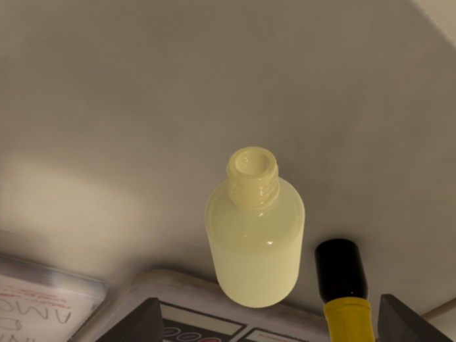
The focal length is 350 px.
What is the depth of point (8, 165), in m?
0.150
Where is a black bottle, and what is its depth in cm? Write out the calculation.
Position in the image: (339, 287)
Edge pixels: (336, 238), (345, 305)
Apparent size = sqrt((345 - 336)^2 + (305 - 238)^2) = 68 px
Actual size ≈ 3.4 cm
Distance from the camera = focal length * actual size / apparent size = 350 * 3.4 / 68 = 17.5 cm
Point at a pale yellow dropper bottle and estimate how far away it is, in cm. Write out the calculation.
Position in the image: (256, 266)
Edge pixels: (205, 227), (304, 227)
Apparent size = 304 - 205 = 99 px
Actual size ≈ 3.7 cm
Distance from the camera = focal length * actual size / apparent size = 350 * 3.7 / 99 = 13.1 cm
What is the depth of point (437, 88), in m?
0.123
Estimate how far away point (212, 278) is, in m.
0.221
